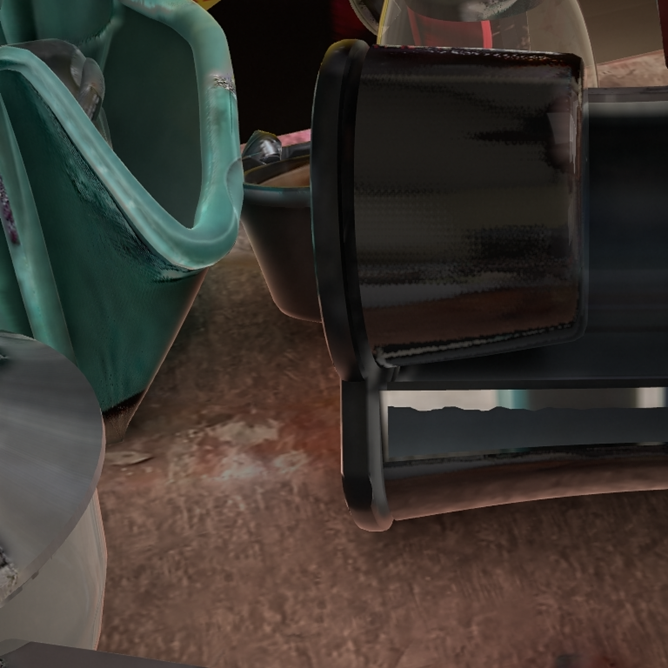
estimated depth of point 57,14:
103.9 centimeters
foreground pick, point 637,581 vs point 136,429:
point 637,581
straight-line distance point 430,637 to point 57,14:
50.1 centimeters
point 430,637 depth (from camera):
70.3 centimeters
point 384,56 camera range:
65.9 centimeters
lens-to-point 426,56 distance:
65.9 centimeters
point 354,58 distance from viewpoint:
66.8 centimeters
